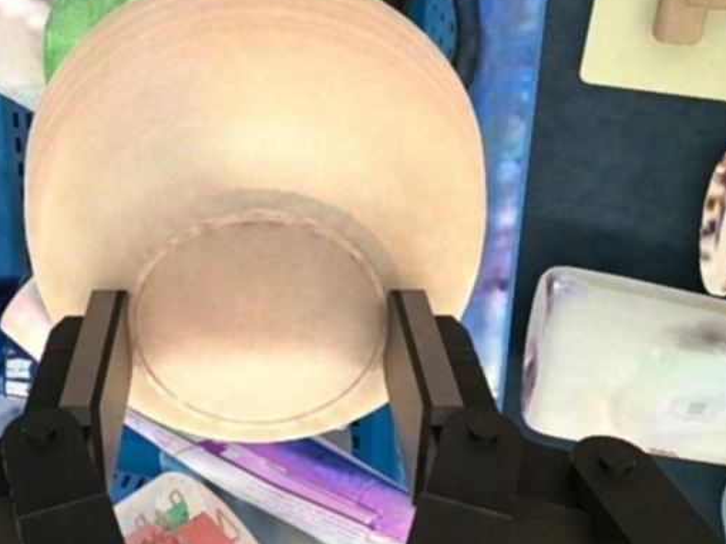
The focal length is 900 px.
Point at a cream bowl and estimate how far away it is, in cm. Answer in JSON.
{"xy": [275, 138], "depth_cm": 17.3}
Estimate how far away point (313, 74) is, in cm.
18.0
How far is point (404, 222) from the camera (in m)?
0.179
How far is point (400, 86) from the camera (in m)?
0.188
